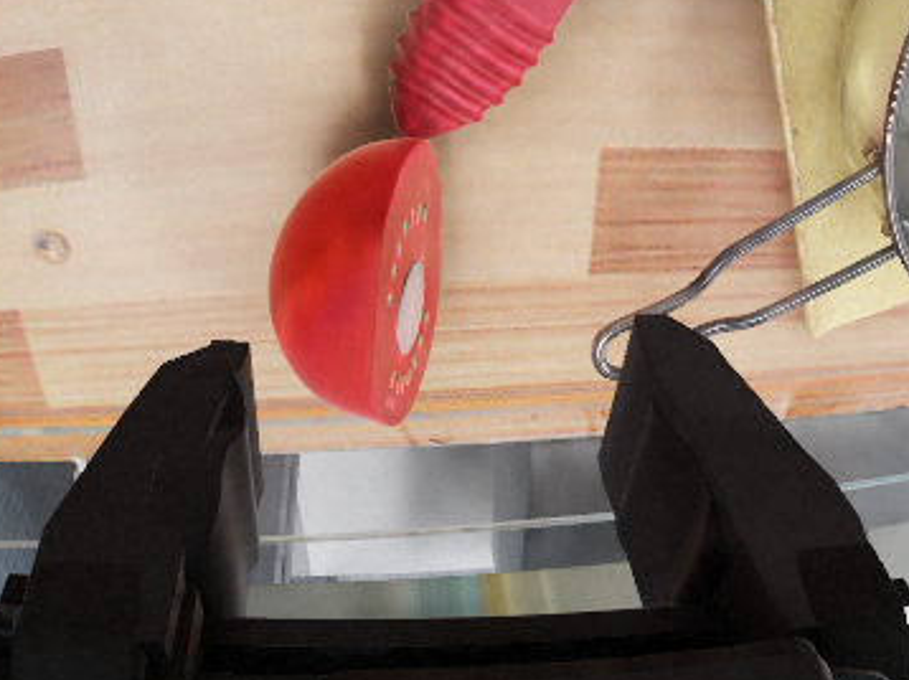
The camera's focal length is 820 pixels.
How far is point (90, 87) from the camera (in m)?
0.16
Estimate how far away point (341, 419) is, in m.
0.21
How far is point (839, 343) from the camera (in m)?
0.19
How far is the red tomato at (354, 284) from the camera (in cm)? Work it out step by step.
Actual size ≈ 4.6 cm
Edge pixels: (354, 150), (354, 415)
Size in pixels = 415 - 150 = 265 px
Distance from the camera = focal length × actual size / size in pixels = 820 × 4.6 / 265 = 14.2 cm
